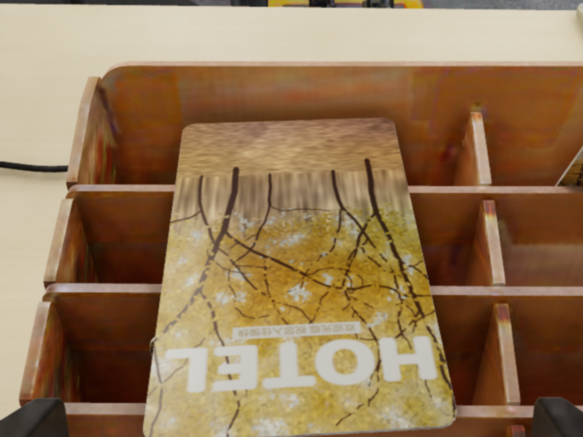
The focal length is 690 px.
For the TCP to aim directly at the surface at 206,187, the required in-plane correction is 2.4cm left and 2.1cm up.
The approach depth from the fingertips to the card at pixel 272,257 is about 4.0cm.
The depth of the surface at 206,187 is 16.0cm.
Depth-wise, along the approach, the surface at 396,424 lies in front of the fingers by 0.6cm.
The left/right displacement of the card at pixel 272,257 relative to the tool tip is 0.7cm left.
